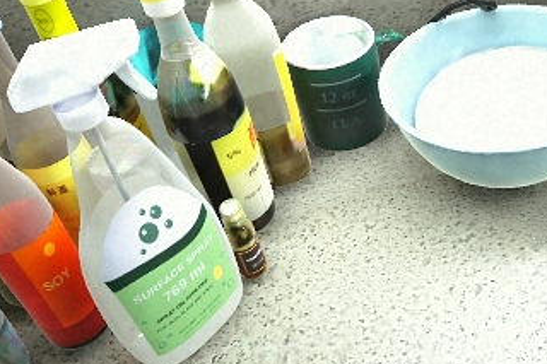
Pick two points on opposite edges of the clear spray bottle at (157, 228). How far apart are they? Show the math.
Actual size ~ 10.1 cm
Opposite edges: (82, 266), (209, 203)
Size in pixels = sqrt((209 - 82)**2 + (266 - 203)**2) = 142 px
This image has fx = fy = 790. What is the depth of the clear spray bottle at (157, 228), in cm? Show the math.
Depth = focal length * actual size / size in pixels = 790 * 10.1 / 142 = 56.2 cm
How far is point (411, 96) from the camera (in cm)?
75.6
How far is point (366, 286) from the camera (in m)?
0.663
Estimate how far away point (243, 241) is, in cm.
65.3
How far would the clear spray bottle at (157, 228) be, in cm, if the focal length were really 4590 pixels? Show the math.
Depth = focal length * actual size / size in pixels = 4590 * 10.1 / 142 = 326.5 cm
